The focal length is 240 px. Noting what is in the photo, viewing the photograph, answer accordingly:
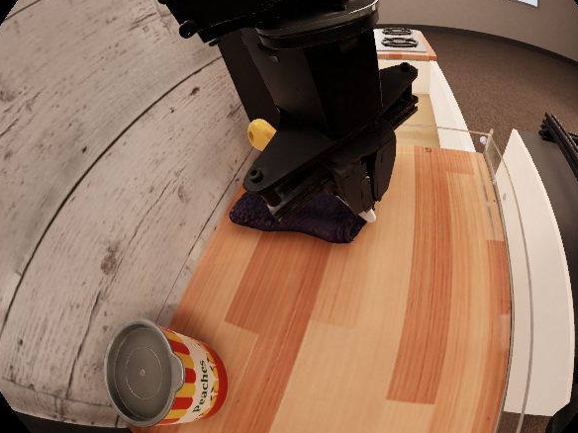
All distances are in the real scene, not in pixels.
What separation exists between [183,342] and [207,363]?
2.0cm

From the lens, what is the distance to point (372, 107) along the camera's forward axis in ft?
0.264

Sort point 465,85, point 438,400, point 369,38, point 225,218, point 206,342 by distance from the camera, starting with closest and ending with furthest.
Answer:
point 369,38
point 438,400
point 206,342
point 225,218
point 465,85

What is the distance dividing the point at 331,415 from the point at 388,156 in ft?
0.477

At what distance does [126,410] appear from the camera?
3.19 inches

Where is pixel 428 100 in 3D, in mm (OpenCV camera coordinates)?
(294, -245, 405)

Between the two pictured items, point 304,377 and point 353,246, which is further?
point 353,246

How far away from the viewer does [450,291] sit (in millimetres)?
125

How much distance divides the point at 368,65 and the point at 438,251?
0.439 feet

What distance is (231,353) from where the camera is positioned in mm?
141

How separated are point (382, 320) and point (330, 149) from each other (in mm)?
108

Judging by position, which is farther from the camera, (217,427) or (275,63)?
(217,427)

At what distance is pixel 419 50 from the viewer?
369mm

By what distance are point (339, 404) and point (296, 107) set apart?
0.509 feet

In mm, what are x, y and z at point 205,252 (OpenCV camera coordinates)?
(-73, 32, 200)

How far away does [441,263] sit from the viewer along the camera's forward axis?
5.43 inches

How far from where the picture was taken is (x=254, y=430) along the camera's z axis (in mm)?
105

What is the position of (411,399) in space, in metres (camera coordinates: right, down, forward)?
(0.068, 0.105, 0.095)

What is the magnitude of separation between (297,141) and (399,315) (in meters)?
0.118

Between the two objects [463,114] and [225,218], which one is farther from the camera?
[463,114]

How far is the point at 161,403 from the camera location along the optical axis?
8.6 centimetres

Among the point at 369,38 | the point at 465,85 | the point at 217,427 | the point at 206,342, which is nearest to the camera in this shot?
the point at 369,38

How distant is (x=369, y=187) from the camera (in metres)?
0.116
